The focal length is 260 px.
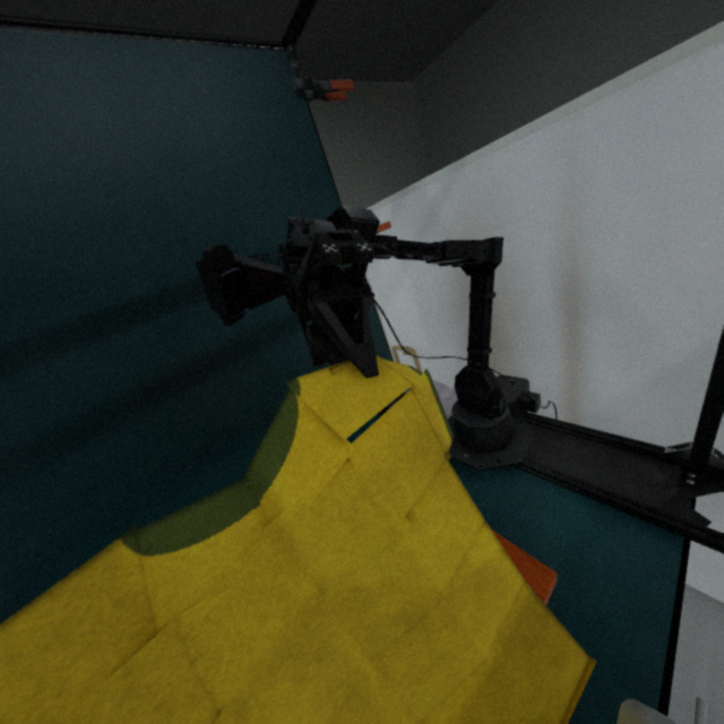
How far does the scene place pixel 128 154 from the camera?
1.606 ft

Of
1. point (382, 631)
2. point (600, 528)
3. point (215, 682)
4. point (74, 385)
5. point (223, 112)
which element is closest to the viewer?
point (215, 682)

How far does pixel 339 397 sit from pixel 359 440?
0.037 meters

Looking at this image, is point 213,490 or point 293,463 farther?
point 213,490

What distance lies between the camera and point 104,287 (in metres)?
0.494

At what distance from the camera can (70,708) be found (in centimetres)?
12.8

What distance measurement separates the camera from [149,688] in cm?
14.6

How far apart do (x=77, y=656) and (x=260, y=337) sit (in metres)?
0.601

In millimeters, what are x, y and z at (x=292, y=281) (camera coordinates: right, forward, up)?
(-72, 267, 84)

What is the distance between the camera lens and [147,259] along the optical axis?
0.526m

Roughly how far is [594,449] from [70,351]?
1.062 metres

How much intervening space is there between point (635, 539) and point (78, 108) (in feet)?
3.841

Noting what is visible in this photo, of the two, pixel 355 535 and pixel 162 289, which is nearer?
pixel 355 535

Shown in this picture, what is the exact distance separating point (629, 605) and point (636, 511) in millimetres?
143

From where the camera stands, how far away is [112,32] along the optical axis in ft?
1.517

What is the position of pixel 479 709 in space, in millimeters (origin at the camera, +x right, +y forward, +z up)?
(100, 220, -296)

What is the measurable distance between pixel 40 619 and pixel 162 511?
0.587 m

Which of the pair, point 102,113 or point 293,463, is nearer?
point 293,463

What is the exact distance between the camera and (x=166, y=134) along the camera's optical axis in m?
0.519

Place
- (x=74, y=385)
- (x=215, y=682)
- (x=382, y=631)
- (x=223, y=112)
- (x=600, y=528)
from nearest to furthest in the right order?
(x=215, y=682) → (x=382, y=631) → (x=600, y=528) → (x=74, y=385) → (x=223, y=112)

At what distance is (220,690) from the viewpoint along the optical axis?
6.49 inches

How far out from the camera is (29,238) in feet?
1.418

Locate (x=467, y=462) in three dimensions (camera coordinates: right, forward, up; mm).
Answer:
(239, 584, -226)
